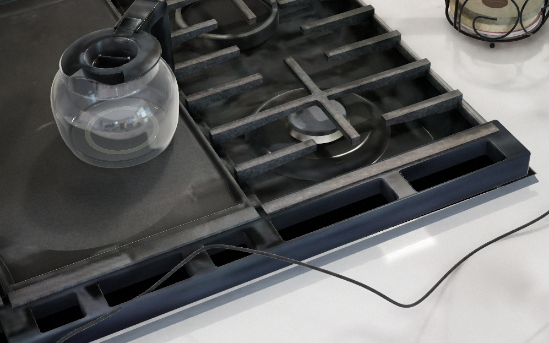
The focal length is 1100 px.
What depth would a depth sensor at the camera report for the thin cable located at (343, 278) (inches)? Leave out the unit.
35.0
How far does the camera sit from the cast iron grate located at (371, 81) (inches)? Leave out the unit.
44.5
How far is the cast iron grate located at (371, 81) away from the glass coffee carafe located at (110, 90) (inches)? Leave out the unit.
11.2
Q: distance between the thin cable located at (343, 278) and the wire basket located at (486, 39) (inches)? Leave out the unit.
17.2
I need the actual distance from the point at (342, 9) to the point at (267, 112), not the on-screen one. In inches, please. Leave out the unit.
9.6
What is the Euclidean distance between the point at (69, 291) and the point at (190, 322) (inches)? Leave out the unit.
4.2
